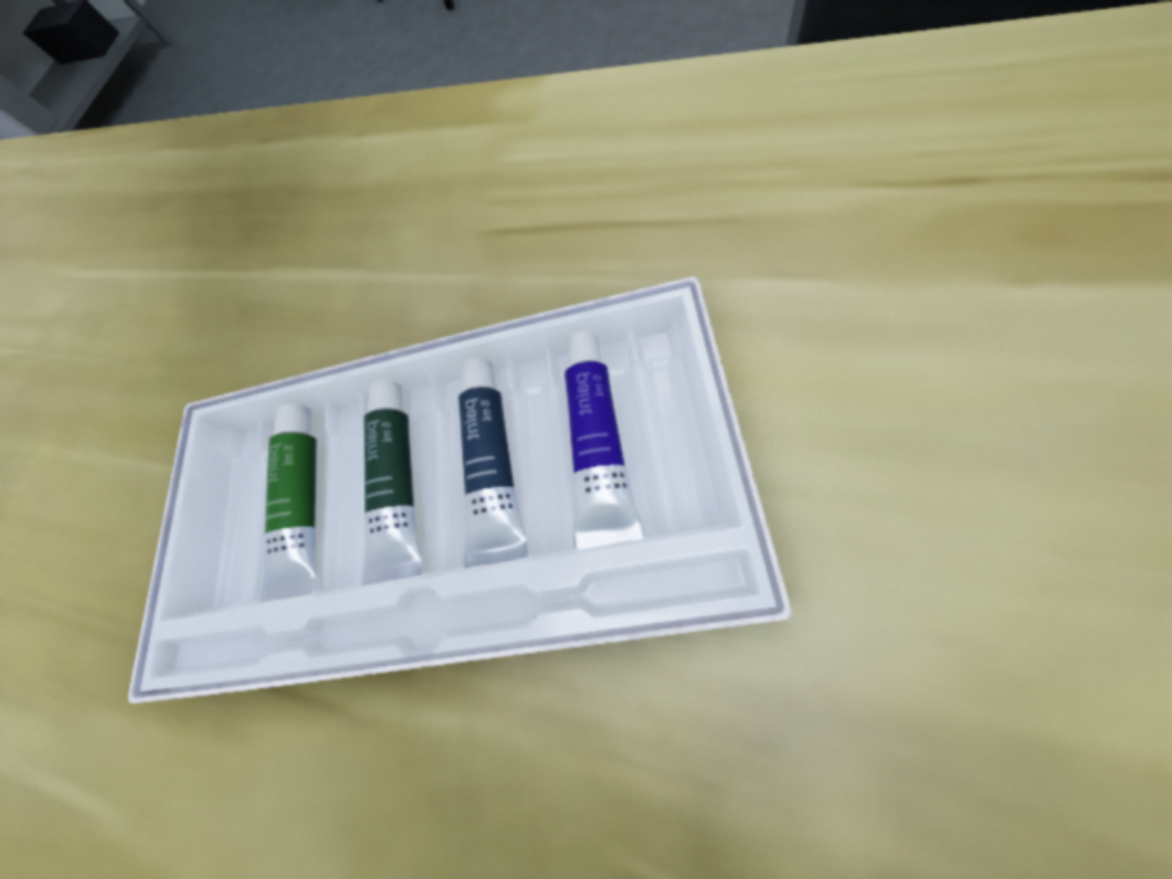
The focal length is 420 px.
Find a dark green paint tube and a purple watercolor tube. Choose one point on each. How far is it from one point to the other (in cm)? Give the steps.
Dark green paint tube: pixel (386, 473), depth: about 12.7 cm
Purple watercolor tube: pixel (617, 519), depth: about 11.4 cm
Gap in the image plane: about 7.0 cm
Depth gap = 12.7 - 11.4 = 1.3 cm
Total distance = sqrt(gap in the image plane^2 + depth gap^2) = sqrt(7.0^2 + 1.3^2) = 7.1 cm
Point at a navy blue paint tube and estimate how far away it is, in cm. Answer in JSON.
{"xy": [490, 455], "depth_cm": 12.2}
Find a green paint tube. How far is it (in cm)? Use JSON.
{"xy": [283, 533], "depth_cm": 12.9}
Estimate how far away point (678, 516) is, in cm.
11.7
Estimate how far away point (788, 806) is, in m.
0.096
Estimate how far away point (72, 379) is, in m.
0.192
